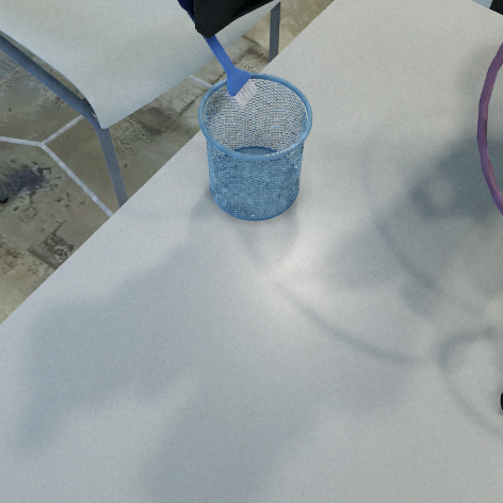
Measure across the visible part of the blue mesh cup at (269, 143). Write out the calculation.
True span ≈ 8.3 cm
Edge pixels: (207, 154), (306, 138)
Span in pixels = sqrt((306 - 207)^2 + (154 - 138)^2) = 100 px
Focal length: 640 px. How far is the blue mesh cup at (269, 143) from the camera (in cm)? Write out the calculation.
Depth = focal length * true span / span in pixels = 640 * 8.3 / 100 = 53.1 cm
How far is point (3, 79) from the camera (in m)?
1.960
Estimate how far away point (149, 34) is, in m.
1.125
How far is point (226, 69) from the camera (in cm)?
47.5
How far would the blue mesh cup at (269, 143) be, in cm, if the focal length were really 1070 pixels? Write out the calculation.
Depth = focal length * true span / span in pixels = 1070 * 8.3 / 100 = 88.8 cm
